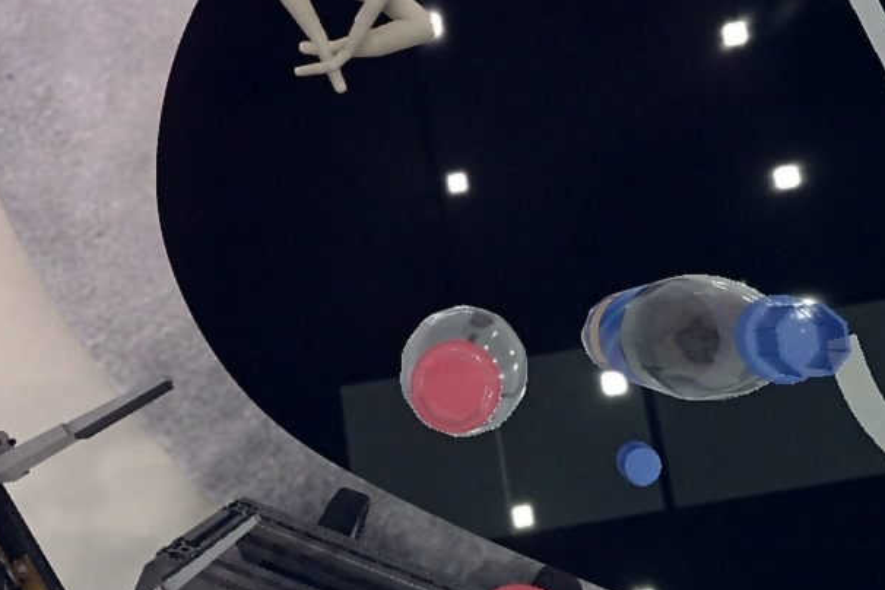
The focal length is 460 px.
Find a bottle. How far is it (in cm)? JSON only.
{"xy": [482, 354], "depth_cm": 15.8}
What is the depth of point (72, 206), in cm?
77.7
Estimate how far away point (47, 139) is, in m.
0.79
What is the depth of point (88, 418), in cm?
23.6
